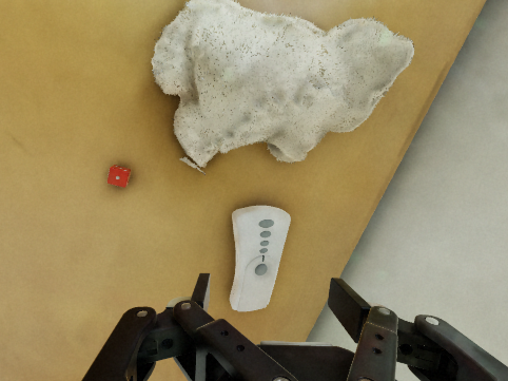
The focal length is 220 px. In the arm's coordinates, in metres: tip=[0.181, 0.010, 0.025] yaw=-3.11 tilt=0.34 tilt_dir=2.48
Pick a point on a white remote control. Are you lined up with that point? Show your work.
White remote control: at (272, 227)
Where the gripper would land: (241, 240)
Gap right in the picture ≈ 0.031 m
Gap up in the picture ≈ 0.013 m
Picture right, in the arm's axes = (cos(yaw), sin(yaw)) = (cos(-3.11), sin(-3.11)) = (-1.000, -0.032)
Picture up, in the arm's axes = (-sin(yaw), cos(yaw)) = (0.032, -1.000)
Move = gap right * picture right + gap up * picture up = 0.031 * (-1.000, -0.032) + 0.013 * (0.032, -1.000) = (-0.031, -0.014) m
New position = tip + move = (0.181, 0.010) + (-0.031, -0.014) = (0.150, -0.004) m
Distance to move = sqrt((-0.031)^2 + (-0.014)^2) = 0.034 m
Lined up (within 0.02 m)? 0.034 >= 0.02, so no
